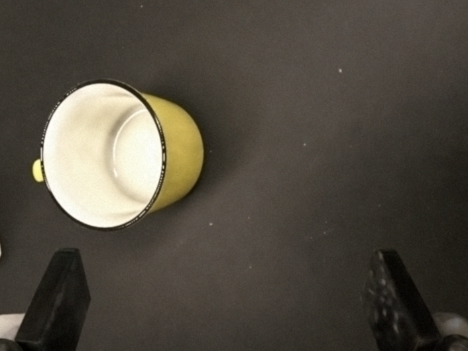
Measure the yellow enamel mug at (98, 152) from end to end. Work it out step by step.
Real size ≈ 11.2 cm
Endpoints: (43, 131), (190, 189)
Size in the image = sqrt((190 - 43)^2 + (189 - 131)^2) = 158 px
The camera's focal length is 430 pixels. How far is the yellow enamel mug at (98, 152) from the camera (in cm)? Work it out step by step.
Depth = focal length * real size / size in the image = 430 * 11.2 / 158 = 30.5 cm
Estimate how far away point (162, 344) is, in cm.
35.6
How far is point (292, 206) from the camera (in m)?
0.313
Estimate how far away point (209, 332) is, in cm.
34.1
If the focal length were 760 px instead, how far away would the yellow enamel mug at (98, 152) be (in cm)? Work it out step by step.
Depth = focal length * real size / size in the image = 760 * 11.2 / 158 = 53.9 cm
